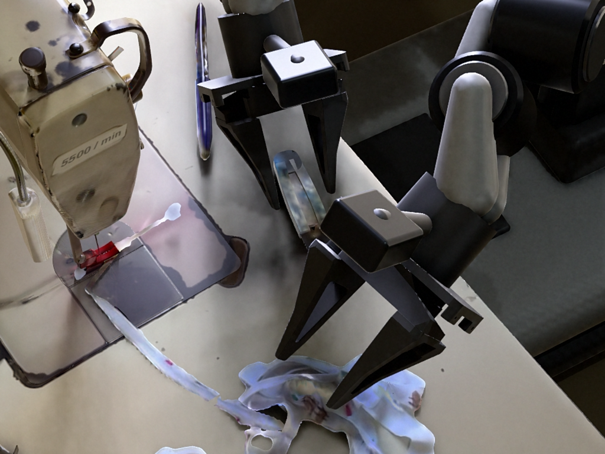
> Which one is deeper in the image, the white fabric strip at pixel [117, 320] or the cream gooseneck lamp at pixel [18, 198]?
the white fabric strip
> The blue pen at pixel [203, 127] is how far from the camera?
about 110.6 cm
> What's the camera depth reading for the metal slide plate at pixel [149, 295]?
about 104.2 cm
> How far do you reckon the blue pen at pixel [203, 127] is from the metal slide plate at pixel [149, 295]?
about 14.4 cm
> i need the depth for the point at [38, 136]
about 85.9 cm
